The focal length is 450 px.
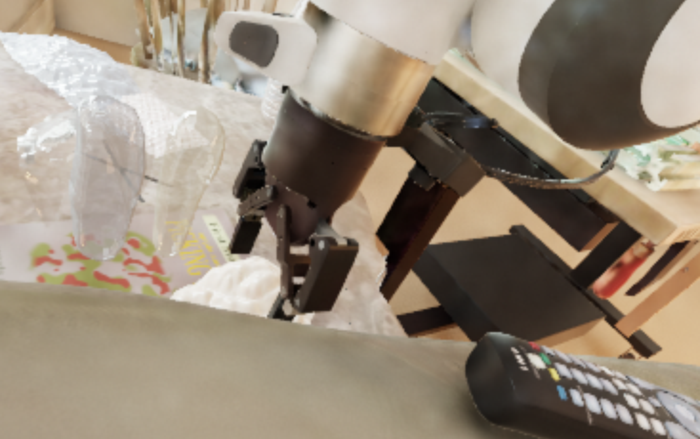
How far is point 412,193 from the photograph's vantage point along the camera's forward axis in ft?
2.549

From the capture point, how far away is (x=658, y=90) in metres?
0.212

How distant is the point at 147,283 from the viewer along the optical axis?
1.191 feet

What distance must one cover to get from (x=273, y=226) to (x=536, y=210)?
39.3 cm

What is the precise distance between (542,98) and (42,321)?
0.247 m

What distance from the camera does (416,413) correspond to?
19.7 centimetres

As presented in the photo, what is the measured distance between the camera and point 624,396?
217 mm

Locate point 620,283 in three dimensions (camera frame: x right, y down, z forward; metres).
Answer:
(0.350, 0.094, 0.656)

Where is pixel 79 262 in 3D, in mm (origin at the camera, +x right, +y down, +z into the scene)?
(-233, 38, 351)

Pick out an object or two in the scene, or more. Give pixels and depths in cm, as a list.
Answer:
- black remote [624, 403]: 21.2 cm

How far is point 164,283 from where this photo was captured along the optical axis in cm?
37.1

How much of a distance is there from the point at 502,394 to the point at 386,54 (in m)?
0.179

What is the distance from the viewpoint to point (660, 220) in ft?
1.660

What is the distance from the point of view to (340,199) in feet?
1.029
